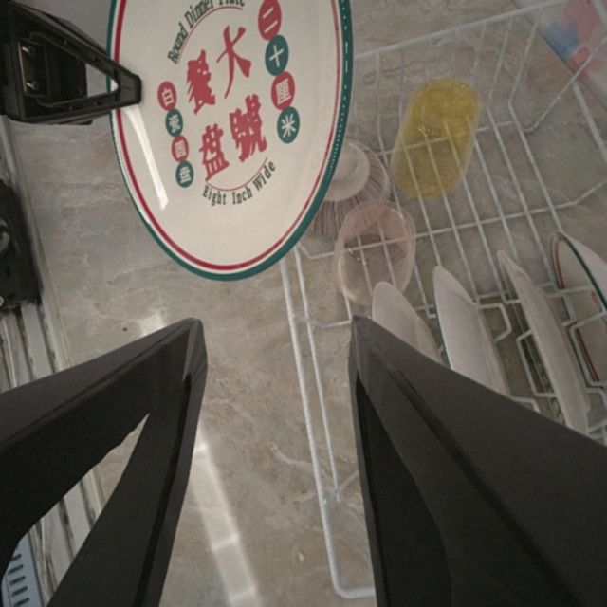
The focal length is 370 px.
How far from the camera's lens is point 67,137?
0.548 m

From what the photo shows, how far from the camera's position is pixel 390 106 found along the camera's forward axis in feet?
1.573

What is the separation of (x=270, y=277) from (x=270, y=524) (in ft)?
0.870

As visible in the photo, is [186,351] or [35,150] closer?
[186,351]

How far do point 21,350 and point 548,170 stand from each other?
26.51 inches

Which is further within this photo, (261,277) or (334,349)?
(261,277)

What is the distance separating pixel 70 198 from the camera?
51.9cm

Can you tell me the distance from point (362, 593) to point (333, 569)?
0.077 feet

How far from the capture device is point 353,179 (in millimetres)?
374

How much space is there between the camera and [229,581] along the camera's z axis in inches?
14.71

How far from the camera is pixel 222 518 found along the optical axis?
0.389m

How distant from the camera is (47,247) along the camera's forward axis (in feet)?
1.657

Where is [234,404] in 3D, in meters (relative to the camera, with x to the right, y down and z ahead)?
(-0.076, 0.112, 0.416)

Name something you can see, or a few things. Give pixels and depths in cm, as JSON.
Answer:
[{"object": "white wire dish rack", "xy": [573, 84], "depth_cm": 37.9}, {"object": "large white plate", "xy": [207, 168], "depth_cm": 23.8}, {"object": "yellow clear glass", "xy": [447, 134], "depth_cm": 32.8}, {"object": "pink clear glass", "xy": [374, 238], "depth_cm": 31.6}]

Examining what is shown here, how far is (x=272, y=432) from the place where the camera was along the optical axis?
0.402 meters

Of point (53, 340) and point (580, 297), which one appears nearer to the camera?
point (580, 297)

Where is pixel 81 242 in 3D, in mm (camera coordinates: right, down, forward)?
(-297, -82, 499)

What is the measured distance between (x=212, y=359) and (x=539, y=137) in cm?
46.2
